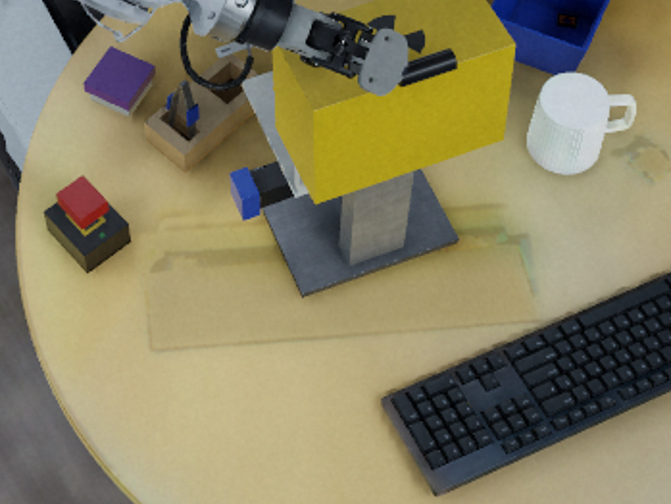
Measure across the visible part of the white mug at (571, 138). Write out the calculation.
Real size ≈ 12.3 cm
Opposite edges: (556, 172), (597, 82)
Size in the image = sqrt((597 - 556)^2 + (172 - 82)^2) = 99 px
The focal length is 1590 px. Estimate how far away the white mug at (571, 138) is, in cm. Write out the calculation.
Depth = focal length * real size / size in the image = 1590 * 12.3 / 99 = 197.5 cm
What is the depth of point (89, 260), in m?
1.858
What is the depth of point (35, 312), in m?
1.850
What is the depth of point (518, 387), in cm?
175.4
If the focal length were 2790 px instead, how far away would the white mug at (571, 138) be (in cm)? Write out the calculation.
Depth = focal length * real size / size in the image = 2790 * 12.3 / 99 = 346.6 cm
